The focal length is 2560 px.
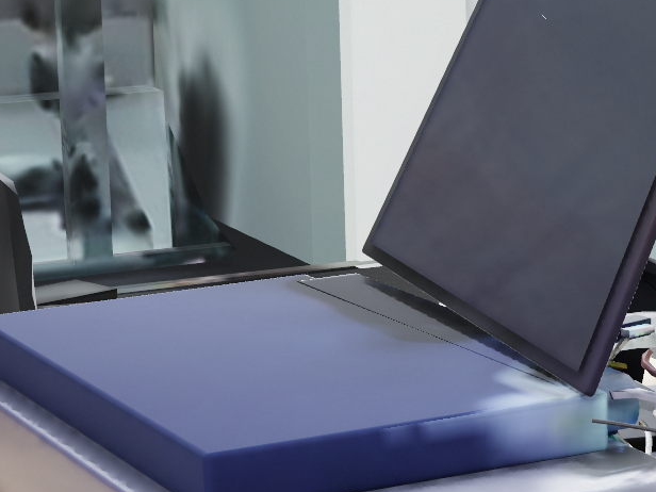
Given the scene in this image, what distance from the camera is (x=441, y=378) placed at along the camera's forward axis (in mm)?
1582

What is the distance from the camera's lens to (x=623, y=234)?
155.2cm

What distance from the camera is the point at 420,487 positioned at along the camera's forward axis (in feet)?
4.864

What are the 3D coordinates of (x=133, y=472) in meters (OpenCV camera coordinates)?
(-0.117, 0.136, 1.540)

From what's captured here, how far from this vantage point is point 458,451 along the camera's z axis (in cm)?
149.5

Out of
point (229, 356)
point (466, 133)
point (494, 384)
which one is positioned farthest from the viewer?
point (466, 133)

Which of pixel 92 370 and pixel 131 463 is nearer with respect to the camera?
pixel 131 463

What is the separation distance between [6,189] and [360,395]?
3.670ft

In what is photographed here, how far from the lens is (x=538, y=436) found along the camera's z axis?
151.6 centimetres

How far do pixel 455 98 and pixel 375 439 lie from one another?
1.437ft

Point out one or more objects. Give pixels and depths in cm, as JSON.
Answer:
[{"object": "dark blue slab", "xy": [371, 382], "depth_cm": 157.9}]

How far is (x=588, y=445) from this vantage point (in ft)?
5.025

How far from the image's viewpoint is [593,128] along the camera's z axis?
1642mm

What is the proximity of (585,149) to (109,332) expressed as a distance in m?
0.355

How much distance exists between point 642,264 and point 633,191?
0.056 metres

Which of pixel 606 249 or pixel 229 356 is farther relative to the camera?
pixel 229 356

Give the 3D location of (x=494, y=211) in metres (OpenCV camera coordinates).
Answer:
(0.112, -0.023, 1.718)

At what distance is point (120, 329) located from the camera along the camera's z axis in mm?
1761
